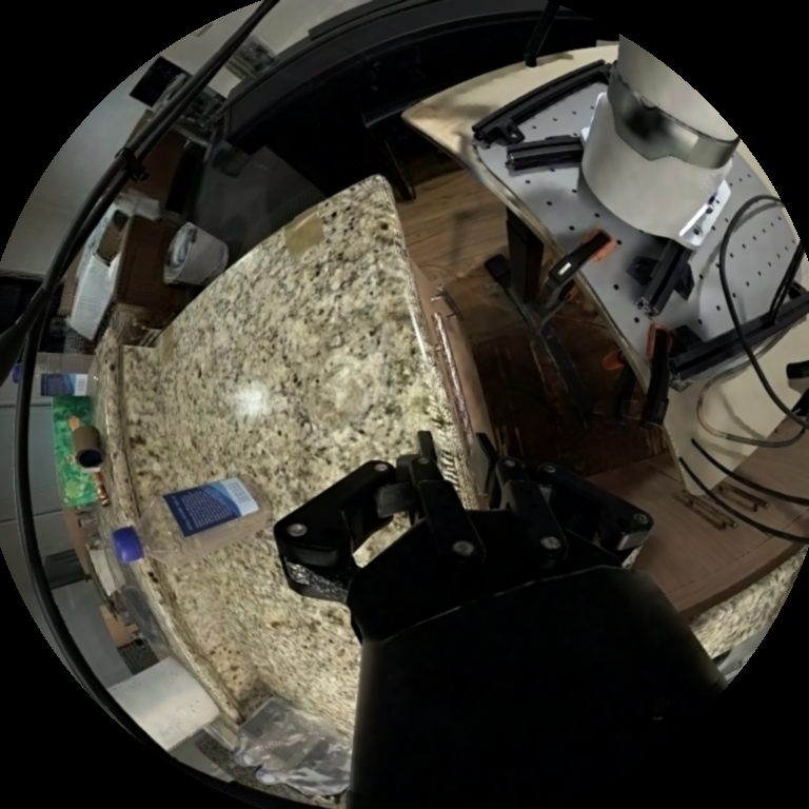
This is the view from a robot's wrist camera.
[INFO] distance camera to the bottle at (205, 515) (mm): 220
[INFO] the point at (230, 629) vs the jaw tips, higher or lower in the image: lower
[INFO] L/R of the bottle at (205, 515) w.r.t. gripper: left
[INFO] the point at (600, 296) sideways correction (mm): right by 175
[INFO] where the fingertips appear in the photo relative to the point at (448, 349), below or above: below
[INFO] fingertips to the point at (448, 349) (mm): 163
